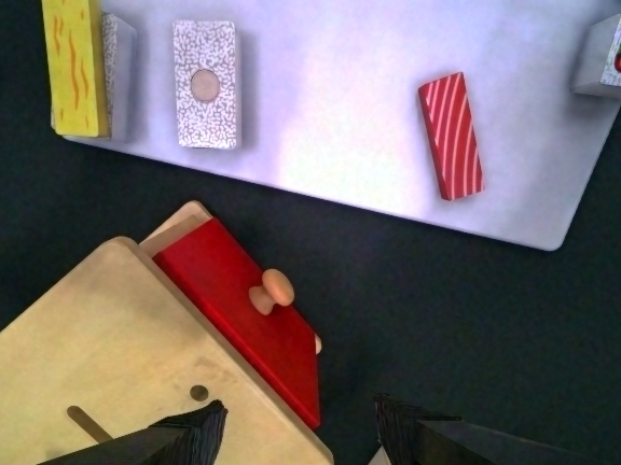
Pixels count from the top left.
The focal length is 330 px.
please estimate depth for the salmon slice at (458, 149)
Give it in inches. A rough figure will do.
That's 8in.
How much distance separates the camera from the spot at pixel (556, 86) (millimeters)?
Depth: 215mm.
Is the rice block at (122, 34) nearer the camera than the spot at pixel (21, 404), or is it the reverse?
The spot at pixel (21, 404) is in front.
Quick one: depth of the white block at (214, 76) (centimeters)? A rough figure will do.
Approximately 19cm.
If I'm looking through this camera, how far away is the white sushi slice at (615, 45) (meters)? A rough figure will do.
About 0.19m.
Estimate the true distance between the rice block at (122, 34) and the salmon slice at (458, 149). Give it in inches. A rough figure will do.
roughly 8in
